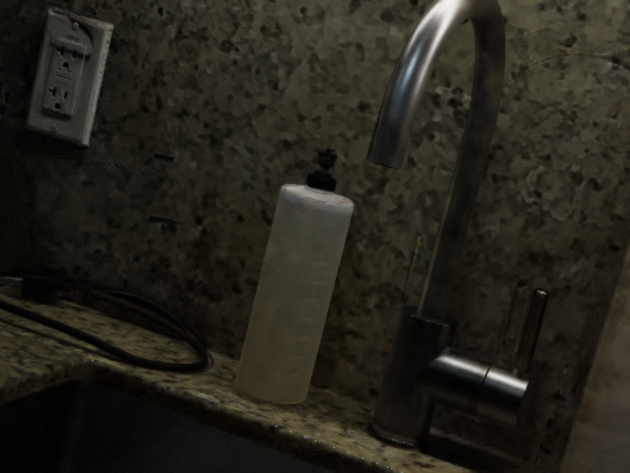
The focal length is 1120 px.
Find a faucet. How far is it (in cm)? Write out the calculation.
Location: (505, 407)
Endpoints: (495, 424), (540, 288)
Span in the image = sqrt((540 - 495)^2 + (424 - 288)^2) = 143 px
Real span: about 11.3 cm
Depth = focal length * real span / span in the image = 1120 * 11.3 / 143 = 88.5 cm
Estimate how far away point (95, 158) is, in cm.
104.2
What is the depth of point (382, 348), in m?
0.968
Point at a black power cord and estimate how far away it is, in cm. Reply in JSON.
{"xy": [30, 287], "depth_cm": 102.2}
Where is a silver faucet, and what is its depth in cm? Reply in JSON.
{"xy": [491, 45], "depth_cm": 82.6}
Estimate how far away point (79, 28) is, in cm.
103.0
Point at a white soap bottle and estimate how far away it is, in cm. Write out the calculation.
Location: (288, 358)
Endpoints: (266, 404), (318, 193)
Span in the image = sqrt((318 - 266)^2 + (404 - 193)^2) = 217 px
Real span: about 17.7 cm
Depth = focal length * real span / span in the image = 1120 * 17.7 / 217 = 91.4 cm
